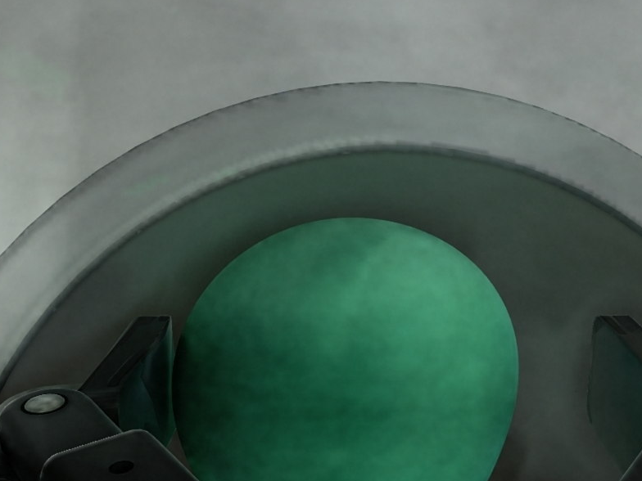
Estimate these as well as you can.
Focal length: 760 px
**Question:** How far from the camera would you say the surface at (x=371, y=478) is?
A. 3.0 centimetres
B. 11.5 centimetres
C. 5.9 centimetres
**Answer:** B.

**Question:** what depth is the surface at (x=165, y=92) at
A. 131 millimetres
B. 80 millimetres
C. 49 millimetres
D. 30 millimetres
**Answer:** A.

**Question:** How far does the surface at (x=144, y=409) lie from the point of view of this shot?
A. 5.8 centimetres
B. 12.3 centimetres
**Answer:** B.

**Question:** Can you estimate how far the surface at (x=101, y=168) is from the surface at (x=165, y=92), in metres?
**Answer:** 0.017 metres.

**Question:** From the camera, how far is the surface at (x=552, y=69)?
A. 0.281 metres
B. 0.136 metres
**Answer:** B.

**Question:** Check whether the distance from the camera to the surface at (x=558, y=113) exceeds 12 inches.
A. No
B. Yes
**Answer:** A.

